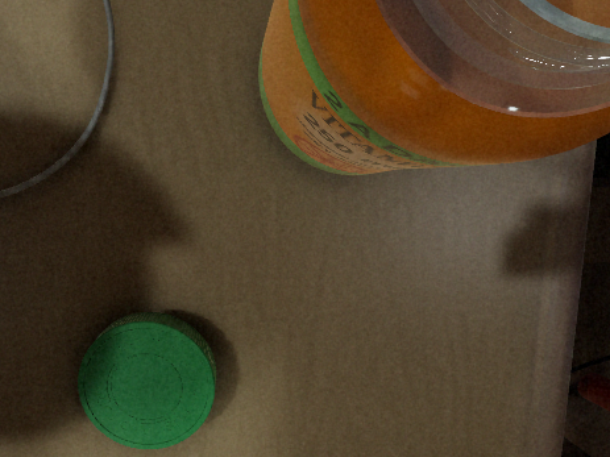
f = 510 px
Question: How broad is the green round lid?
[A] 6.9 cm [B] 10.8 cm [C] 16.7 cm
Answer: [A] 6.9 cm

